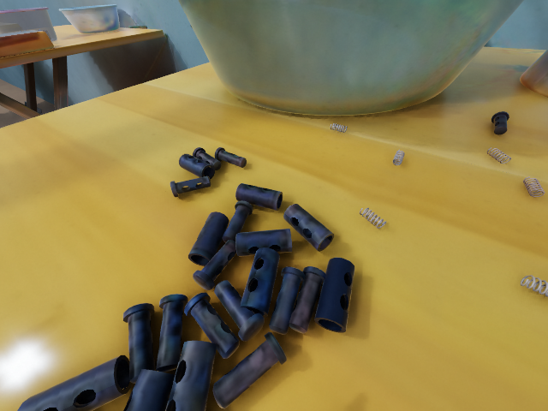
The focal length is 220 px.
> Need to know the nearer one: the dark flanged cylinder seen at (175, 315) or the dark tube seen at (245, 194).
dark flanged cylinder
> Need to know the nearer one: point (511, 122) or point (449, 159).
point (449, 159)
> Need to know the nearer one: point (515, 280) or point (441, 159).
point (515, 280)
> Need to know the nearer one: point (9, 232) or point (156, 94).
point (9, 232)
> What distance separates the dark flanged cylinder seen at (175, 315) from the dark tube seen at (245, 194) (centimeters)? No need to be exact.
5
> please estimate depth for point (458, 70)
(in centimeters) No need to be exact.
14
